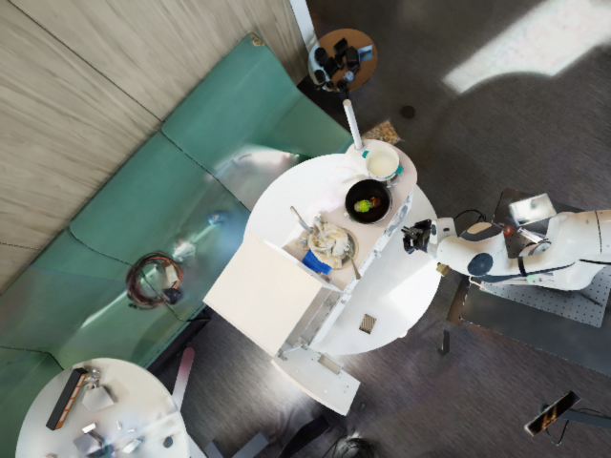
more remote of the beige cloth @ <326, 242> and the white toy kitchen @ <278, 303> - The beige cloth
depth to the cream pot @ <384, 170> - 1.58 m
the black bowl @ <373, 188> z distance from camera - 1.56 m
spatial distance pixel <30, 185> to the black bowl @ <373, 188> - 1.65 m
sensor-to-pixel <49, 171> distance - 2.02 m
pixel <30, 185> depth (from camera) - 2.00 m
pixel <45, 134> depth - 1.87 m
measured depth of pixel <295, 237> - 1.63 m
